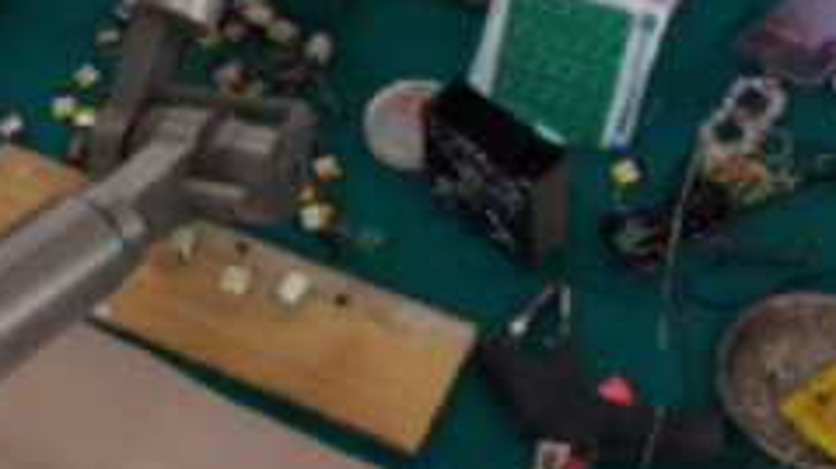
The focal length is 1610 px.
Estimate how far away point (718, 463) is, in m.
1.172
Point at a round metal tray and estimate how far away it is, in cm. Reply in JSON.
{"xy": [823, 330], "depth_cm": 122.8}
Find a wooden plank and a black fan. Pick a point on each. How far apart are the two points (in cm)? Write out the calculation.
Wooden plank: pixel (323, 355), depth: about 126.6 cm
Black fan: pixel (508, 159), depth: about 123.7 cm
Gap in the image plane: about 21.1 cm
Depth gap = 126.6 - 123.7 = 2.9 cm
Total distance = sqrt(gap in the image plane^2 + depth gap^2) = sqrt(21.1^2 + 2.9^2) = 21.3 cm
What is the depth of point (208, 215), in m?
1.110
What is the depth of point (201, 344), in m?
1.287
